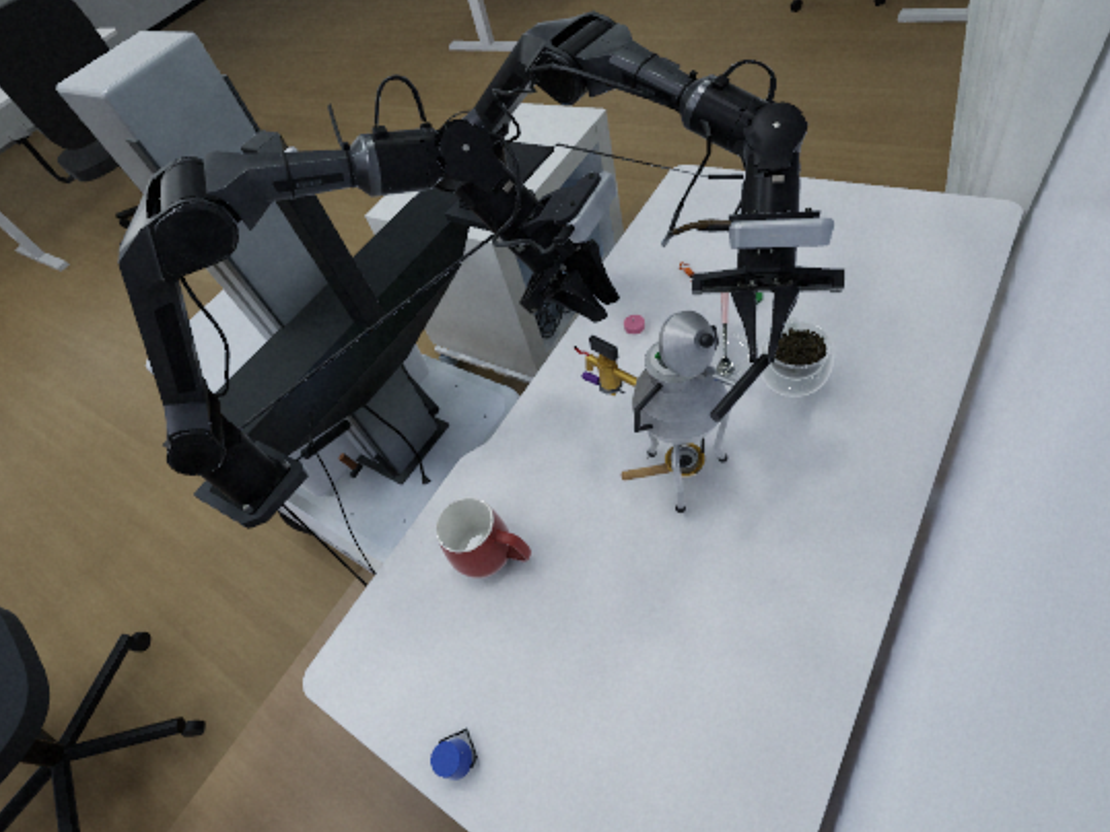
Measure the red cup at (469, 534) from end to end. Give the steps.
Actual size ≈ 11.2 cm
Opposite edges: (444, 507), (501, 568)
Size in pixels = √((501 - 444)² + (568 - 507)²) = 83 px
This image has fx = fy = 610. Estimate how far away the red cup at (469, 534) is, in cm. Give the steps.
Distance from the camera = focal length · actual size / size in pixels = 610 · 11.2 / 83 = 82.3 cm
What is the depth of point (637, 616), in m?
0.770
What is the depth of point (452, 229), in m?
1.119
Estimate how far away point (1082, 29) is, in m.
0.814
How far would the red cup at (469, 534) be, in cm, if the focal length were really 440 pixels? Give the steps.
Distance from the camera = focal length · actual size / size in pixels = 440 · 11.2 / 83 = 59.4 cm
